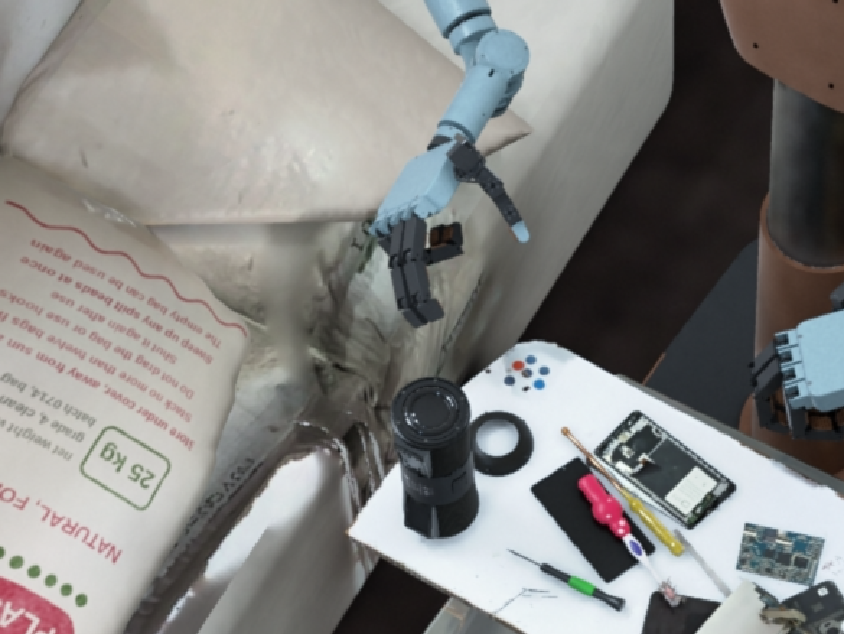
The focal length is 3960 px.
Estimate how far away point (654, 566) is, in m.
4.445
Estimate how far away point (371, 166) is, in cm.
521.9
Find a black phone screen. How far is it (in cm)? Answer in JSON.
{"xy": [577, 520], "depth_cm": 446.9}
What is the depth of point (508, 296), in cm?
564.8
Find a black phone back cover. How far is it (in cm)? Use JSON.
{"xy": [825, 628], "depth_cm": 439.8}
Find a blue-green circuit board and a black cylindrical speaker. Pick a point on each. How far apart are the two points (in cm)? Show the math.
Blue-green circuit board: pixel (795, 548), depth: about 444.9 cm
Black cylindrical speaker: pixel (437, 475), depth: about 432.1 cm
Offset in the image plane: about 40.7 cm
Depth offset = 444.9 - 432.1 = 12.8 cm
Total distance = sqrt(offset in the image plane^2 + depth offset^2) = sqrt(40.7^2 + 12.8^2) = 42.7 cm
